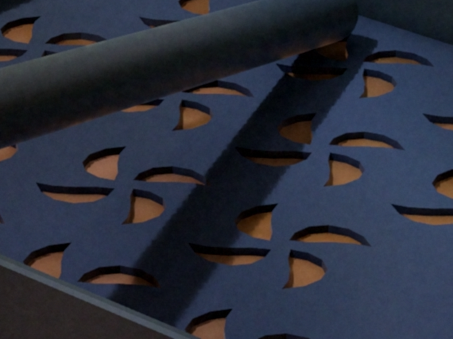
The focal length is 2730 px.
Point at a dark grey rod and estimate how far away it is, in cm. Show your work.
Pixel: (203, 48)
Endpoints: (73, 48), (96, 118)
Size in pixels = sqrt((96 - 73)^2 + (118 - 48)^2) = 74 px
True size ≈ 1.2 cm
Distance from the camera = focal length * true size / size in pixels = 2730 * 1.2 / 74 = 44.3 cm
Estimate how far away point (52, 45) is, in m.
0.557
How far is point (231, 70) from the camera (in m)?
0.502
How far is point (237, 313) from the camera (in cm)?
45.6
